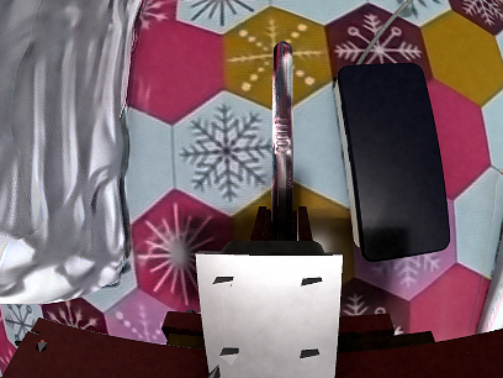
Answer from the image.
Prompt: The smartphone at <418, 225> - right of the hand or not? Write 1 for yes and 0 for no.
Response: 1

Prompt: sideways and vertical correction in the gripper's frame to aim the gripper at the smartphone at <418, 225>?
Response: right 9.6 centimetres; down 2.9 centimetres

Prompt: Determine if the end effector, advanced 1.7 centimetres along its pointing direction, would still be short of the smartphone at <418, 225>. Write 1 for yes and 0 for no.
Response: 1

